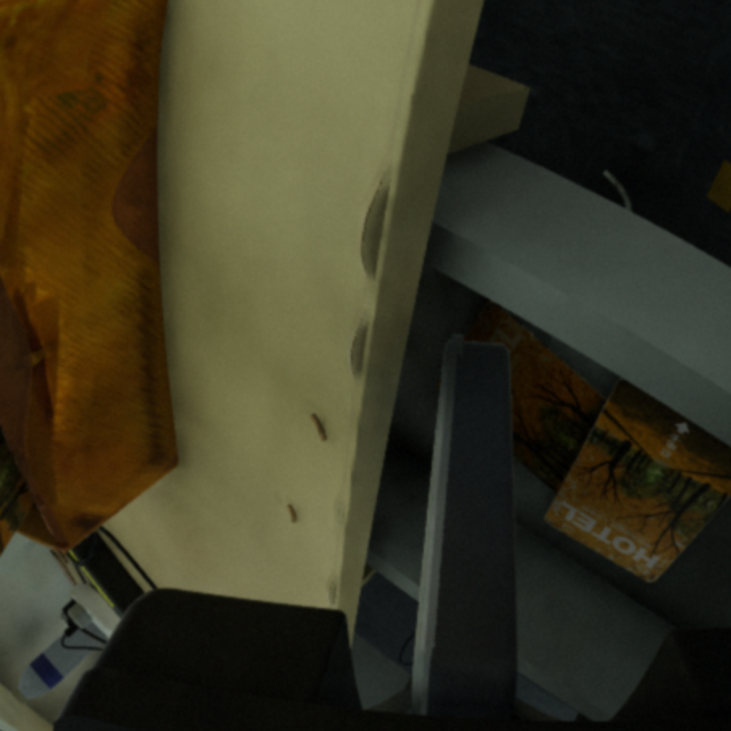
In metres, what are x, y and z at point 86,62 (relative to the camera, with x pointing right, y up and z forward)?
(-0.067, 0.071, 0.128)

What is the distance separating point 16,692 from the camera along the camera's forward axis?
891 mm

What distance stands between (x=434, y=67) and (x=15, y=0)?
0.284 ft

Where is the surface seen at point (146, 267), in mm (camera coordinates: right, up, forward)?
(-68, 31, 188)

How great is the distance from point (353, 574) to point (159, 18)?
7.75 inches

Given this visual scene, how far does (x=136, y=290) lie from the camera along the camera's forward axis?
19.0 centimetres

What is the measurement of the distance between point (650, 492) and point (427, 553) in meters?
0.11

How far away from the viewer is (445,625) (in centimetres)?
11.5

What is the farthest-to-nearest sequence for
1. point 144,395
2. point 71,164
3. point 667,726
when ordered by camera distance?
point 144,395, point 71,164, point 667,726

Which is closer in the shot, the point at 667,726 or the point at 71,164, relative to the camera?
the point at 667,726

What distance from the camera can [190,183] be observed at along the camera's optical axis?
0.531 feet

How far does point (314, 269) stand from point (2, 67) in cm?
8.7

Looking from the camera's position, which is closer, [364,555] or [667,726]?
[667,726]

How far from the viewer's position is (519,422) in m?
0.24

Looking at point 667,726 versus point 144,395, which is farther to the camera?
point 144,395

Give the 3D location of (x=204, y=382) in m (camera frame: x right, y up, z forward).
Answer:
(-0.055, -0.005, 0.212)

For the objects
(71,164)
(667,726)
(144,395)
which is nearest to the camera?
(667,726)

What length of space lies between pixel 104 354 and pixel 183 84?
0.09 metres

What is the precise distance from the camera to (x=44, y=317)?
16.6cm

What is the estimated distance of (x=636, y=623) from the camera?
233mm

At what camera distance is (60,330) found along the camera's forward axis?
0.568 ft

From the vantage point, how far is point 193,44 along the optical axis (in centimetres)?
13.5

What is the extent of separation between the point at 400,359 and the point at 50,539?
0.555ft
